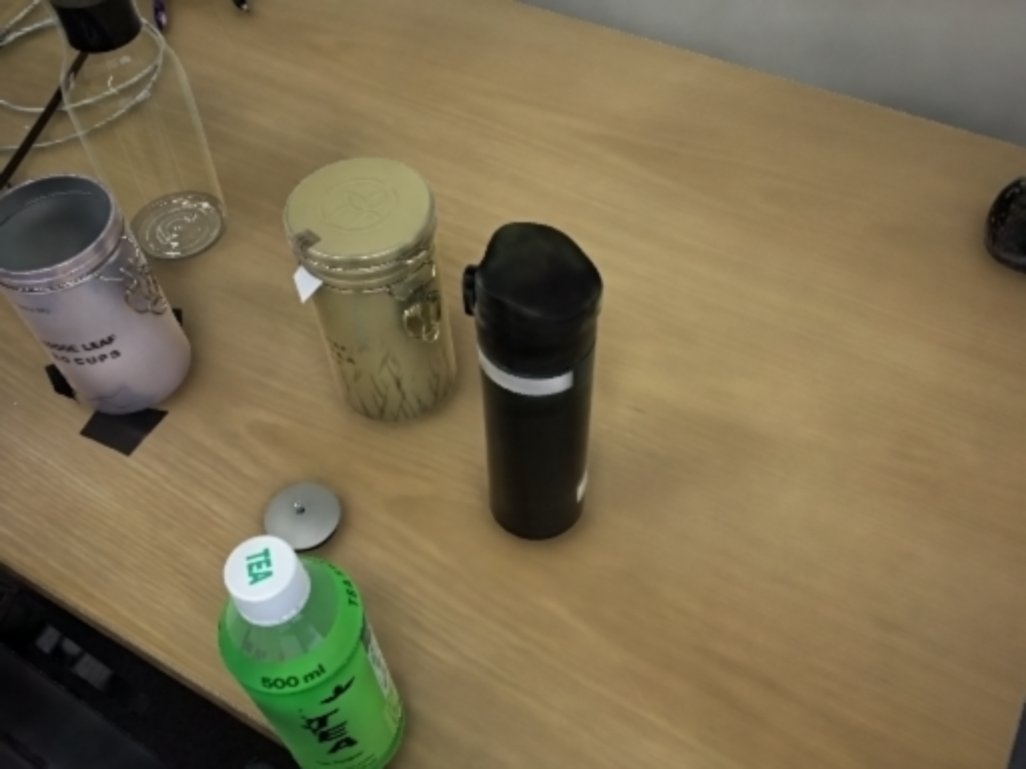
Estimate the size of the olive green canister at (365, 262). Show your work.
Real span ~ 18.6 cm
Endpoints: (353, 158), (385, 422)
Span in pixels = sqrt((385 - 353)**2 + (422 - 158)**2) = 266 px
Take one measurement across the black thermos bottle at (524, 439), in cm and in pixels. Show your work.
Real span ~ 6.1 cm
Endpoints: (484, 440), (588, 438)
Span in pixels = sqrt((588 - 484)**2 + (440 - 438)**2) = 104 px
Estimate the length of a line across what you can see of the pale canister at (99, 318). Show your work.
Real span ~ 17.3 cm
Endpoints: (22, 182), (149, 406)
Span in pixels = sqrt((149 - 22)**2 + (406 - 182)**2) = 257 px
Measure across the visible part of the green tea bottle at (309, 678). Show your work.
Real span ~ 6.2 cm
Endpoints: (259, 708), (376, 640)
Span in pixels = sqrt((376 - 259)**2 + (708 - 640)**2) = 135 px
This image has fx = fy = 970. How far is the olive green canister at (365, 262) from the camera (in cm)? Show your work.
Depth = focal length * real span / span in pixels = 970 * 18.6 / 266 = 67.8 cm
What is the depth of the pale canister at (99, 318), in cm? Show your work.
Depth = focal length * real span / span in pixels = 970 * 17.3 / 257 = 65.3 cm
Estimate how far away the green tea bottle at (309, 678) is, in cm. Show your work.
Depth = focal length * real span / span in pixels = 970 * 6.2 / 135 = 44.5 cm
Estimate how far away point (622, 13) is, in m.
1.09
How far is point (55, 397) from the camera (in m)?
0.72
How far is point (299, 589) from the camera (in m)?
0.41
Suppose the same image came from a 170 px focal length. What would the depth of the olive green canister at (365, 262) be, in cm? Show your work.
Depth = focal length * real span / span in pixels = 170 * 18.6 / 266 = 11.9 cm
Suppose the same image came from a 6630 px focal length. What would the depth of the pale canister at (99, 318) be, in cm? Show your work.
Depth = focal length * real span / span in pixels = 6630 * 17.3 / 257 = 446.3 cm
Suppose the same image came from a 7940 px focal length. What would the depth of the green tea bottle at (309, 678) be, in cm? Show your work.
Depth = focal length * real span / span in pixels = 7940 * 6.2 / 135 = 364.7 cm
